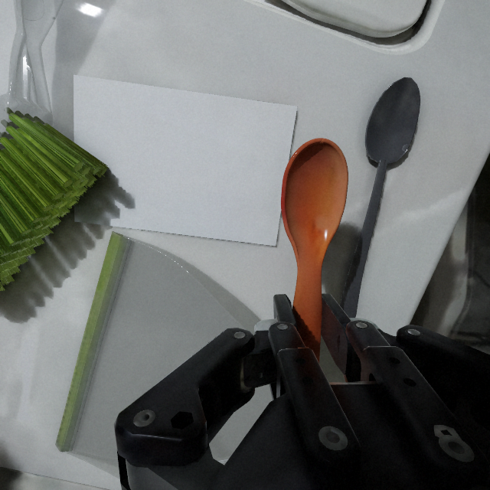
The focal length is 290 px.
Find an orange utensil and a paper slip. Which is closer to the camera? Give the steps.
Orange utensil: at (322, 203), depth ≈ 15.0 cm
Paper slip: at (223, 154), depth ≈ 20.2 cm
Comparison: 15.0 < 20.2
Closer: orange utensil
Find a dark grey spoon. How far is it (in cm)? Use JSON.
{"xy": [404, 102], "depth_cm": 19.0}
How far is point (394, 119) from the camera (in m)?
0.196
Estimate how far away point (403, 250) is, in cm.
22.2
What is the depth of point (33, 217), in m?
0.175
